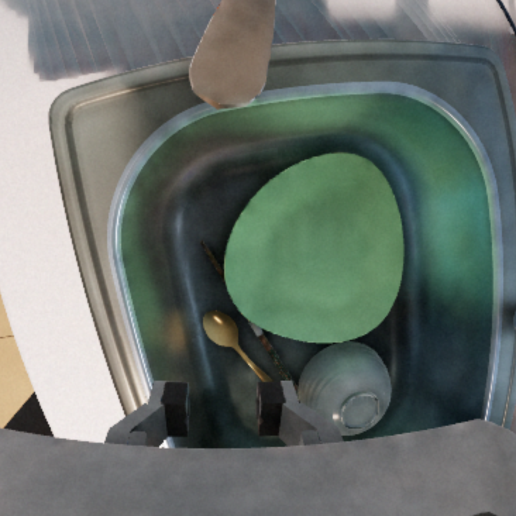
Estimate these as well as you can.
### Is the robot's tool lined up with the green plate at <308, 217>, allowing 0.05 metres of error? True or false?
false

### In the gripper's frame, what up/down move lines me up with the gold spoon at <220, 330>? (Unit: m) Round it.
0.13 metres down

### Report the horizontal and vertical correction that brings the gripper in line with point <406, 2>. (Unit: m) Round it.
0.16 metres to the right; 0.25 metres up

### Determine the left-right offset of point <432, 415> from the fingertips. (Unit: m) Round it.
0.29 metres to the right

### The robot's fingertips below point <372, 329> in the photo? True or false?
true

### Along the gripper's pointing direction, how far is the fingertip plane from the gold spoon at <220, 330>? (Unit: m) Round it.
roughly 0.29 metres

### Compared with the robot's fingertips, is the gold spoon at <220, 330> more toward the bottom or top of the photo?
top

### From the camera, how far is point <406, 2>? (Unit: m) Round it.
roughly 0.23 metres

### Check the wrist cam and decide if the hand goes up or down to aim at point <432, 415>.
down

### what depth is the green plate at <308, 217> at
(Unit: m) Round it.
roughly 0.43 metres

